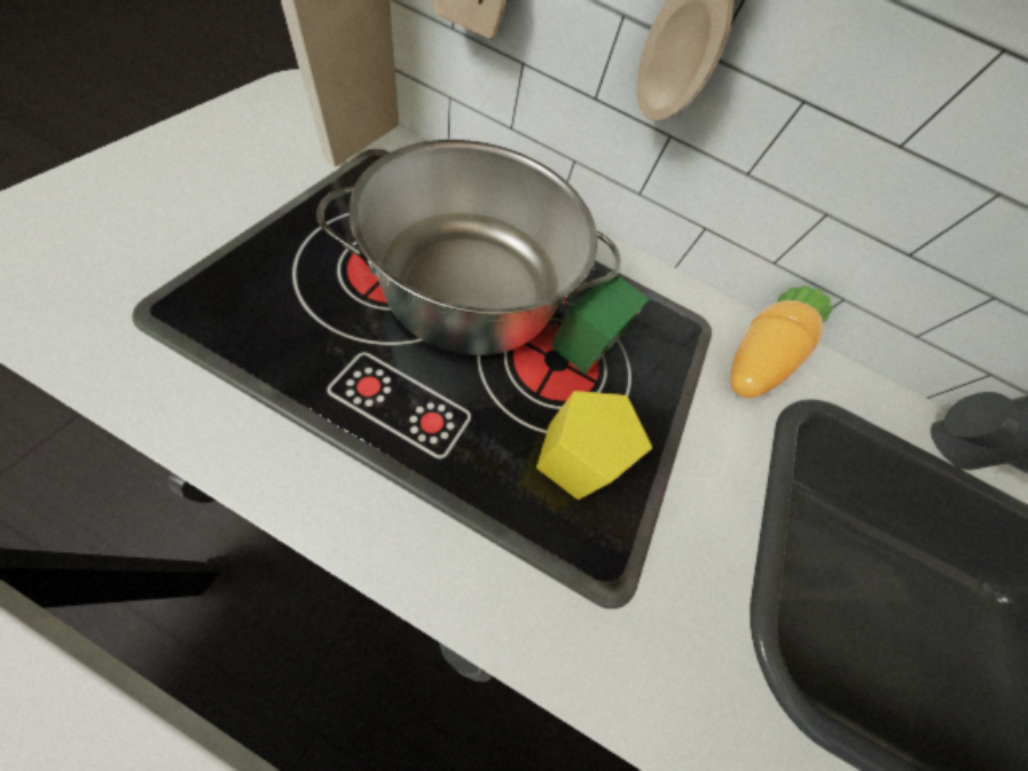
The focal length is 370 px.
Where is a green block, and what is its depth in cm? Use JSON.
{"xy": [583, 331], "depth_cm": 18.9}
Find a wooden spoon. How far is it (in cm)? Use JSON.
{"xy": [688, 63], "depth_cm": 16.9}
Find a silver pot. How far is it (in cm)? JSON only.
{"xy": [518, 236], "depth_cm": 24.3}
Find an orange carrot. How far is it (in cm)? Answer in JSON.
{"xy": [758, 349], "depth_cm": 21.3}
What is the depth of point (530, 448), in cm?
18.5
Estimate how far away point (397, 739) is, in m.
0.536
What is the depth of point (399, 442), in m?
0.175
